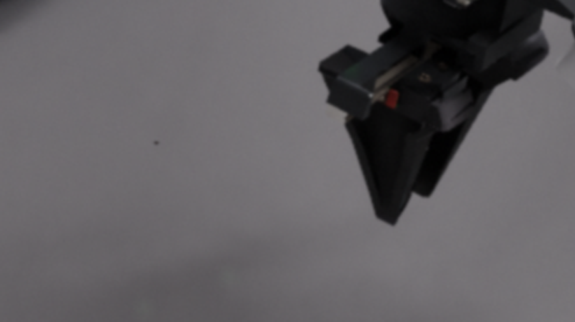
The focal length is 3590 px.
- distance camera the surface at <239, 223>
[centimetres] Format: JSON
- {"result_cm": 167}
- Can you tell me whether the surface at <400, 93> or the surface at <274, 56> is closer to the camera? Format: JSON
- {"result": "surface at <400, 93>"}
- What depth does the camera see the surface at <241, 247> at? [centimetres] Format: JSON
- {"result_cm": 165}
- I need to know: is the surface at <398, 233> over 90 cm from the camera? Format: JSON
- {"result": true}
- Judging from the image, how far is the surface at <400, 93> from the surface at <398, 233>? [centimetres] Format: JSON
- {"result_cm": 22}
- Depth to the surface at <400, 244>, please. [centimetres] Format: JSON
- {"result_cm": 165}
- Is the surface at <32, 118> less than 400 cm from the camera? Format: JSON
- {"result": true}
